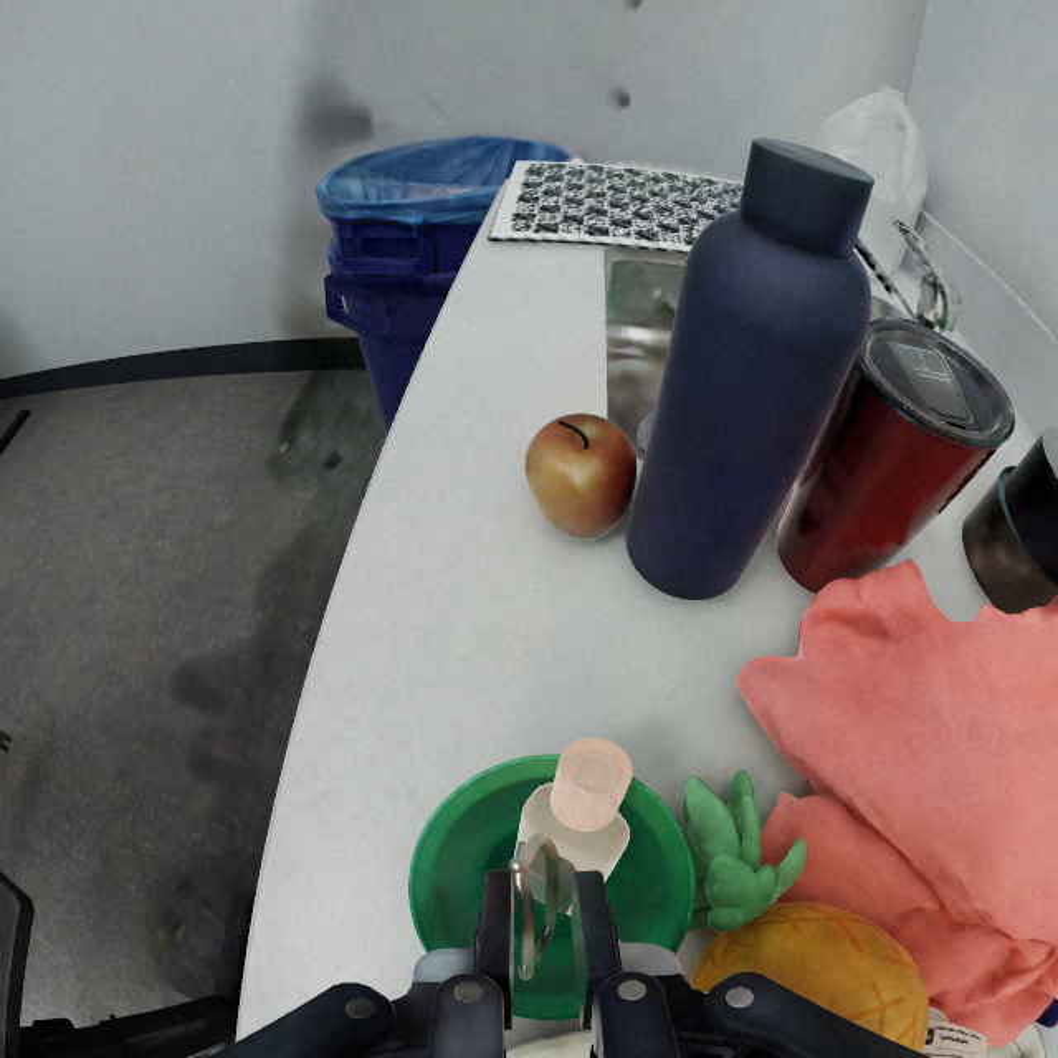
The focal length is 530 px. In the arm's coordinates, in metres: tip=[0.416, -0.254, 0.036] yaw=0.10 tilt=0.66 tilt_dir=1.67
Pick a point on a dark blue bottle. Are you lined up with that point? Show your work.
Dark blue bottle: pixel (723, 443)
Going straight down, the gripper lands at: (540, 891)
Gap right in the image ≈ 0.070 m
Gap up in the image ≈ 0.148 m
Image right, in the arm's axes = (cos(yaw), sin(yaw)) = (cos(0.10), sin(0.10)) = (0.995, 0.100)
Image up, in the arm's axes = (-sin(yaw), cos(yaw)) = (-0.100, 0.995)
Move = gap right × image right + gap up × image up = 0.070 × (0.995, 0.100) + 0.148 × (-0.100, 0.995) = (0.055, 0.154) m
New position = tip + move = (0.416, -0.254) + (0.055, 0.154) = (0.471, -0.100) m
Distance to move = √(0.055² + 0.154²) = 0.164 m
Lined up (within 0.02 m)? 0.164 ≥ 0.02, so no
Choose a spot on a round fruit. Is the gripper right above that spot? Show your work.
Round fruit: pixel (577, 475)
Going straight down, the gripper lands at: (540, 891)
Gap right in the image ≈ 0.021 m
Gap up in the image ≈ 0.190 m
Image right, in the arm's axes = (cos(yaw), sin(yaw)) = (cos(0.10), sin(0.10)) = (0.995, 0.100)
Image up, in the arm's axes = (-sin(yaw), cos(yaw)) = (-0.100, 0.995)
Move = gap right × image right + gap up × image up = 0.021 × (0.995, 0.100) + 0.190 × (-0.100, 0.995) = (0.002, 0.191) m
New position = tip + move = (0.416, -0.254) + (0.002, 0.191) = (0.418, -0.063) m
Distance to move = √(0.002² + 0.191²) = 0.191 m
Lined up (within 0.02 m)? 0.191 ≥ 0.02, so no
